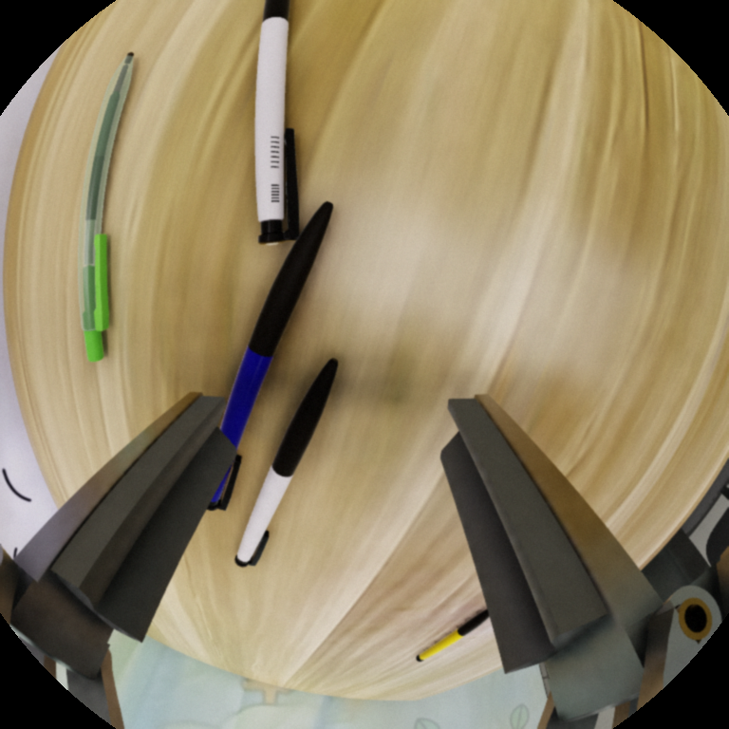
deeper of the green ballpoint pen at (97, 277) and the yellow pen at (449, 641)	The yellow pen
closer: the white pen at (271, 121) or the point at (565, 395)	The white pen at (271, 121)
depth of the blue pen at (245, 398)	100 millimeters
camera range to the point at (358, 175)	82 millimeters
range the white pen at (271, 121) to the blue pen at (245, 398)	92 millimeters
